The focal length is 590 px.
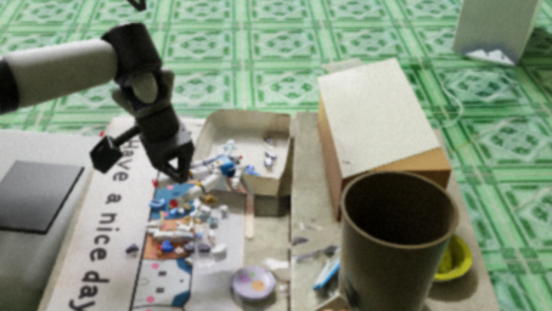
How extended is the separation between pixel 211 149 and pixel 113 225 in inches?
10.53

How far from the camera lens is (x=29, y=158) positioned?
1233mm

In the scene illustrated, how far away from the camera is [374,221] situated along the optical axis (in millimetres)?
856

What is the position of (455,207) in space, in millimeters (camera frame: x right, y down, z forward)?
(227, 66, 756)

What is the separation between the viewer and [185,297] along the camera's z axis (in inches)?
34.91

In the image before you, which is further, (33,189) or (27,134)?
(27,134)

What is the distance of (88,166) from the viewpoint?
121.6cm

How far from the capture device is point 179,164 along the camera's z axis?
3.034ft

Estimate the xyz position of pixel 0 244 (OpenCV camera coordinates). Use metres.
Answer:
(-0.492, 0.159, 1.031)

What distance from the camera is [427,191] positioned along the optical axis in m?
0.802

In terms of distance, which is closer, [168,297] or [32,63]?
[32,63]

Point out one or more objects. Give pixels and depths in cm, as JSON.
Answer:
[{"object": "tall open container", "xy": [413, 231], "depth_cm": 84.7}, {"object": "round purple container", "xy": [255, 290], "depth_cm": 88.7}]

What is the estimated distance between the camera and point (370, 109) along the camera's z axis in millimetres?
1075

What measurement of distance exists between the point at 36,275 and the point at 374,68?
2.457 feet

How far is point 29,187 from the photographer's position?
3.767ft

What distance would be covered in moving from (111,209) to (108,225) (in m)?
0.041

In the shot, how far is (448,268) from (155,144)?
0.476 m

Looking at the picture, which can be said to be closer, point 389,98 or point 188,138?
point 188,138
